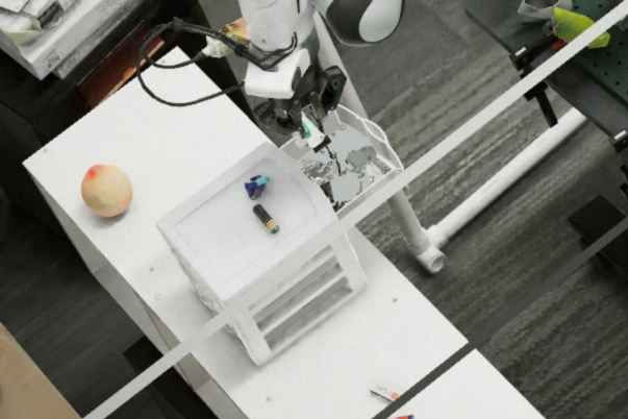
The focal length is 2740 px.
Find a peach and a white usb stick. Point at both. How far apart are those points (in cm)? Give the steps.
Peach: pixel (110, 192), depth: about 395.6 cm
White usb stick: pixel (384, 394), depth: about 371.9 cm
Offset across the image: about 48.3 cm
Depth offset = 395.6 - 371.9 = 23.7 cm
Straight-line distance = sqrt(offset across the image^2 + depth offset^2) = sqrt(48.3^2 + 23.7^2) = 53.8 cm
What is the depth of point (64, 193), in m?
4.051
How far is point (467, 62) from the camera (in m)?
5.087
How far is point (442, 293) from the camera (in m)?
4.820
